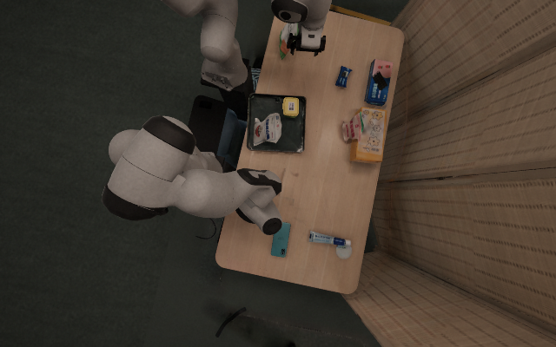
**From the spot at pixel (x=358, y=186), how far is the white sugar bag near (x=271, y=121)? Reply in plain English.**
Roughly 52 cm in a straight line.

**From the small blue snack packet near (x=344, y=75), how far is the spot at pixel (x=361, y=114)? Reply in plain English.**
Roughly 23 cm in a straight line.

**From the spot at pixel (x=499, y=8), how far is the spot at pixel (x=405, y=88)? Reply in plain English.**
Roughly 62 cm in a straight line.

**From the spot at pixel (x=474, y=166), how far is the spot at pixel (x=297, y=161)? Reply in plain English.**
Roughly 70 cm in a straight line.

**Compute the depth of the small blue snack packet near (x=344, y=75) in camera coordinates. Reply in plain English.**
Its depth is about 120 cm.

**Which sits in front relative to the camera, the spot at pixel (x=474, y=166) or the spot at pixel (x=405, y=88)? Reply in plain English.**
It looks like the spot at pixel (x=474, y=166) is nearer.

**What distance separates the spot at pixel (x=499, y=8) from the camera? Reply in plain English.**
I'd estimate 89 cm.

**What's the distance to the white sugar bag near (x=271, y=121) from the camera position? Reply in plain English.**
About 110 cm.

